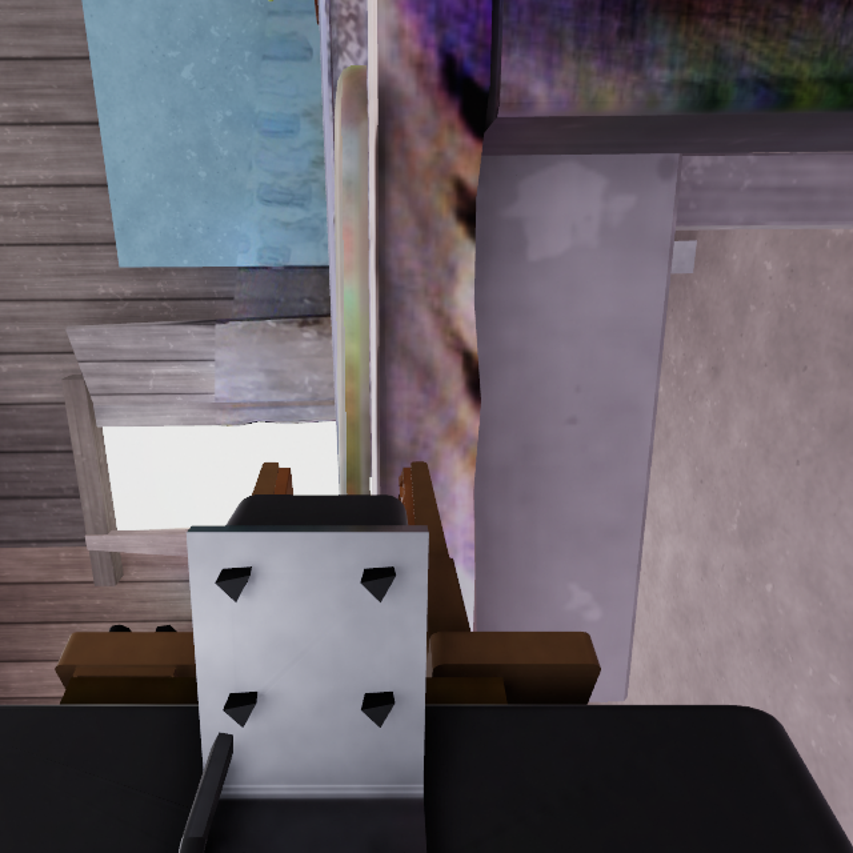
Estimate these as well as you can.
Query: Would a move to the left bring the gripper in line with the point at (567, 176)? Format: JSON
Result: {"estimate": false}
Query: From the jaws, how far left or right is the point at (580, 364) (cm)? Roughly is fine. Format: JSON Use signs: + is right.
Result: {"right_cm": 9}
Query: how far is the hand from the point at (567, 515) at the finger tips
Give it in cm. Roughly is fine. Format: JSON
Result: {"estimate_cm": 14}
